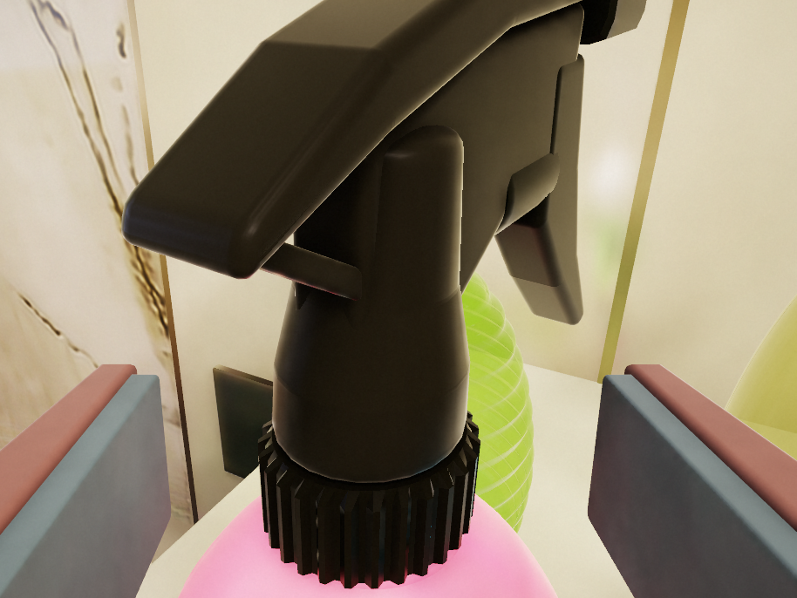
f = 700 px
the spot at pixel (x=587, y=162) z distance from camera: 324 millimetres
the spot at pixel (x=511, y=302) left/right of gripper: Right
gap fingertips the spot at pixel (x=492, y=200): 34 millimetres
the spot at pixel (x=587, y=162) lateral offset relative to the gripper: Right: 106 millimetres
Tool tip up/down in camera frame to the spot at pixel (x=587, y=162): Up
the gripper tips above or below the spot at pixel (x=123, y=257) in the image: Below
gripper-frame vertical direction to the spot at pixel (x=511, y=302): Down
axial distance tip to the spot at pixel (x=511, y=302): 279 millimetres
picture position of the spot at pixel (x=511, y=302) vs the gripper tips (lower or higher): Higher
